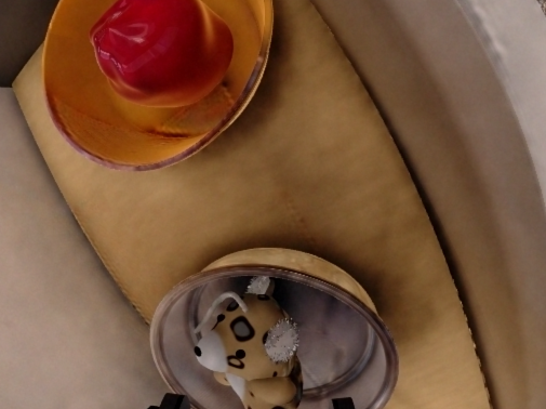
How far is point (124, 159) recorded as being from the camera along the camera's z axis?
90 mm

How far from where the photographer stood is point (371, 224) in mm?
113

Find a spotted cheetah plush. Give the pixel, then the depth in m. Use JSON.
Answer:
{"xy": [264, 361], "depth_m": 0.094}

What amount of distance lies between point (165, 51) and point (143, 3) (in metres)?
0.015

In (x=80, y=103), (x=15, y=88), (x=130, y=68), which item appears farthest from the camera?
(x=15, y=88)

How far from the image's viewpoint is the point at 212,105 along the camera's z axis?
109 mm

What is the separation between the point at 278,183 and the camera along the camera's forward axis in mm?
116

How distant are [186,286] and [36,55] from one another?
0.139m

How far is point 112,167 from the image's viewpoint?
86 millimetres

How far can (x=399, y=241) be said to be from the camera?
0.113m

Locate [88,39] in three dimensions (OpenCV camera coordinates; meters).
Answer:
(-0.072, -0.064, 0.096)

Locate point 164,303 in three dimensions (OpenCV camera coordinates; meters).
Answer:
(-0.039, 0.035, 0.104)

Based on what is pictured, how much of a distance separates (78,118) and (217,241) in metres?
0.073

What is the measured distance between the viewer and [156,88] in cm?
8.2

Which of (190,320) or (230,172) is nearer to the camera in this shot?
(230,172)

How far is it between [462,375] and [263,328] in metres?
0.112

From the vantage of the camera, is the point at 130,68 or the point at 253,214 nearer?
the point at 130,68

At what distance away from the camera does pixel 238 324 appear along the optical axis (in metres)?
0.101
